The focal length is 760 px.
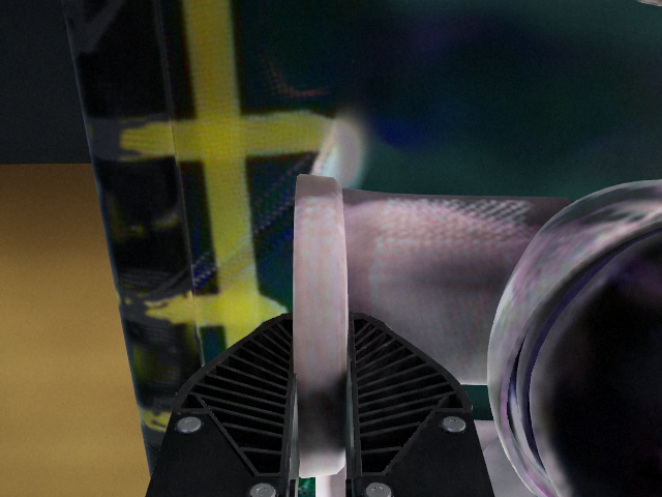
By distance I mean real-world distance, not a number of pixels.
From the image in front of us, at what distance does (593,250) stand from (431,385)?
0.143 ft

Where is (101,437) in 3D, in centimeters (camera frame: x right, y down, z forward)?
(-41.9, 34.6, 138.8)

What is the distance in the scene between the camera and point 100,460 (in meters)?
1.420

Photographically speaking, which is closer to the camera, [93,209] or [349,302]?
[349,302]

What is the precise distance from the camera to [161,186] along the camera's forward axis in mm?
279

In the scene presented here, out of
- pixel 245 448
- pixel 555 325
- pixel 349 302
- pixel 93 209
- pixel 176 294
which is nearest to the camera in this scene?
pixel 245 448

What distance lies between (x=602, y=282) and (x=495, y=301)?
1.63 inches

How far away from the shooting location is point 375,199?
212 millimetres

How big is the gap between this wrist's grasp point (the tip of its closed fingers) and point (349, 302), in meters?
0.015

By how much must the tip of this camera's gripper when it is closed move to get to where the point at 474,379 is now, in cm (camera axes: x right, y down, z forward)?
(4.0, 0.7, 1.1)

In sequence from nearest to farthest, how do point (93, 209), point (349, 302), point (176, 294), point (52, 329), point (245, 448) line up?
1. point (245, 448)
2. point (349, 302)
3. point (176, 294)
4. point (93, 209)
5. point (52, 329)

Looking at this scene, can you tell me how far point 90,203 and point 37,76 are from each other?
0.398m

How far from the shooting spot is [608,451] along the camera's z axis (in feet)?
0.457

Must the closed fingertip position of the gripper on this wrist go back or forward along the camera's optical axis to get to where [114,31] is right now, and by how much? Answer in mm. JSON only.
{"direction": "forward", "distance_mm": 56}

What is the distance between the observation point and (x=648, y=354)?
0.447 feet

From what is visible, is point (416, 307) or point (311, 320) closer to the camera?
point (311, 320)

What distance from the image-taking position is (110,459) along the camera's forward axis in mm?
1417

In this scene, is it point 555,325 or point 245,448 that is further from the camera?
point 555,325

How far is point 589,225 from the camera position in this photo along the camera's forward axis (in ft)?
0.540

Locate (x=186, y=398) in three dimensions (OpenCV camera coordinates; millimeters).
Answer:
(-30, 31, 155)

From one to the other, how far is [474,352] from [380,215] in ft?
0.145

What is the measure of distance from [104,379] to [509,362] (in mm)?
1242

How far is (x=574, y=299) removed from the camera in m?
0.160

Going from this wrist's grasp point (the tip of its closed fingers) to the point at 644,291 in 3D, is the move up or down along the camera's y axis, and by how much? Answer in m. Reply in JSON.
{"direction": "up", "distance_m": 0.020}

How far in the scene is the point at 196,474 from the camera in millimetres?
133

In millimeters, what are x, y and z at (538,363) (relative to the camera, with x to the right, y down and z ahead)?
(45, 25, 163)

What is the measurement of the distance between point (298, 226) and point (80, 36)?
0.417 feet
